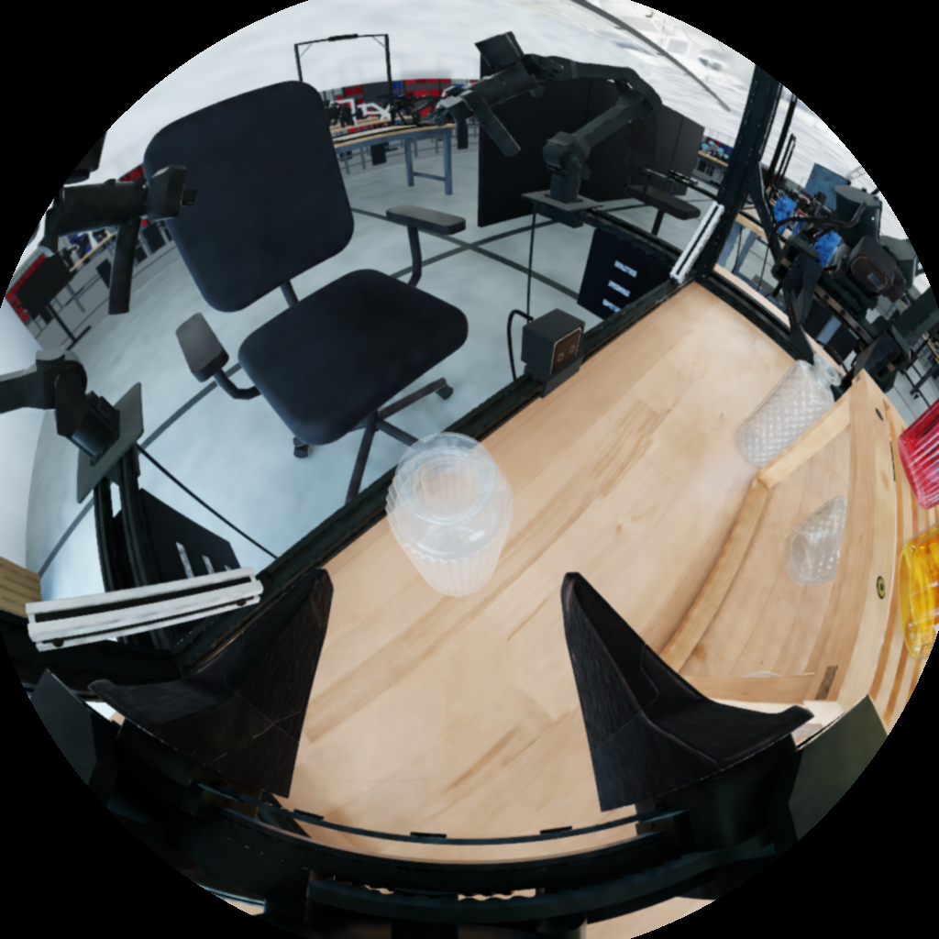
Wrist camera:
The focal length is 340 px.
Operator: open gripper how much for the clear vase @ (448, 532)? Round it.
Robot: 2 inches
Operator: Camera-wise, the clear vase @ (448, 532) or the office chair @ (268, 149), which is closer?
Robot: I'd say the clear vase.
